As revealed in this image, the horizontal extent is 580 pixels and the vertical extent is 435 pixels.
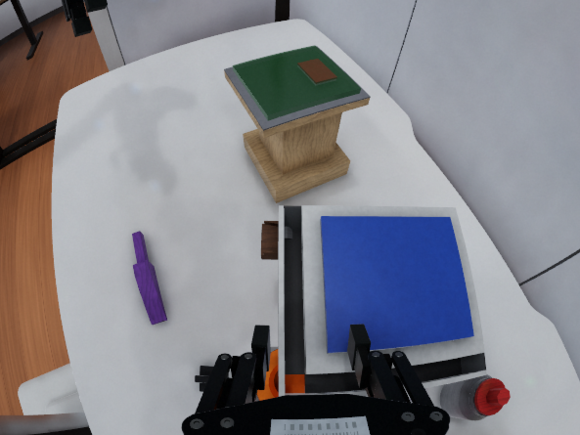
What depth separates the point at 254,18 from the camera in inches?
26.01

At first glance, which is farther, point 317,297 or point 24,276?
point 24,276

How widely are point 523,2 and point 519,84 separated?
0.100m

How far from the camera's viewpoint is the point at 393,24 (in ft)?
1.386

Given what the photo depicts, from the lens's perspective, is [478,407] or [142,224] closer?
[478,407]

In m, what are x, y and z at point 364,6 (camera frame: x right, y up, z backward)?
(0.132, 0.379, -0.456)

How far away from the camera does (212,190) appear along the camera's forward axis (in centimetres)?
40.2

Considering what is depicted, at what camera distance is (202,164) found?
423 mm

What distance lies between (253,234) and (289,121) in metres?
0.153

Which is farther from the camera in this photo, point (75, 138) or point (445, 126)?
point (75, 138)

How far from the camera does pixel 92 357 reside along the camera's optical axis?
0.289 m

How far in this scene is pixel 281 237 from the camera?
8.60 inches

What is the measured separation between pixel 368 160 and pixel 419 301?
0.282 m

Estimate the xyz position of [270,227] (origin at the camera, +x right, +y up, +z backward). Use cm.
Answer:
(-1.6, -0.8, -25.3)

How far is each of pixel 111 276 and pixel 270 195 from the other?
0.230 meters

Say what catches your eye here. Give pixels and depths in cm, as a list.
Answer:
- thin square panel (392,288): 19.4 cm
- purple tapered block (140,269): 32.3 cm
- stopper (488,393): 22.0 cm
- square-topped stand (288,150): 34.3 cm
- green square panel (288,76): 29.6 cm

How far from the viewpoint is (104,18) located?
0.462 m

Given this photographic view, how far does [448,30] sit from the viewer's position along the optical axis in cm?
33.3
